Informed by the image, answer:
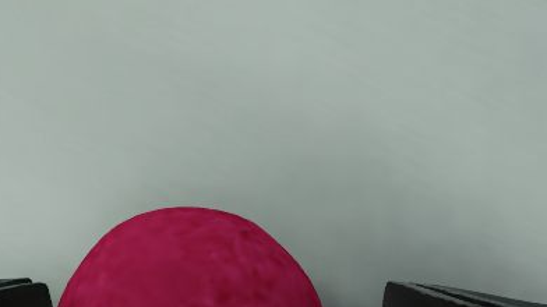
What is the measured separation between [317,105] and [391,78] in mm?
22

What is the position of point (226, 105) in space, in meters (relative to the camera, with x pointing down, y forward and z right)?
(-0.012, 0.156, -0.012)

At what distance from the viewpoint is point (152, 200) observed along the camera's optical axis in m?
0.15

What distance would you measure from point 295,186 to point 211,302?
7.6 cm

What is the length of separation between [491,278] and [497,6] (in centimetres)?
7.5

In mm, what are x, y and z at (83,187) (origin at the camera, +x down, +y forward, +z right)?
(8, 146, -46)

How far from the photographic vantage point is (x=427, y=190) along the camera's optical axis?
157 millimetres

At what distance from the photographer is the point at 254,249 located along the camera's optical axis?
83 millimetres

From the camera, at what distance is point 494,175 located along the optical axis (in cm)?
16.0

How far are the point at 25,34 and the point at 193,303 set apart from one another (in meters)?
0.10

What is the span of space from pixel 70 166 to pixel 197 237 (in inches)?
2.93

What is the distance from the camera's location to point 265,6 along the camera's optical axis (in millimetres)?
164

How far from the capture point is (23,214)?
14.3 cm

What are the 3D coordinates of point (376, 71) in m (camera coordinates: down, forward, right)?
(-0.022, 0.163, 0.027)

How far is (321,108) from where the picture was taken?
0.16 metres

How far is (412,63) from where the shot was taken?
165mm

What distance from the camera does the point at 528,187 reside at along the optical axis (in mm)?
161
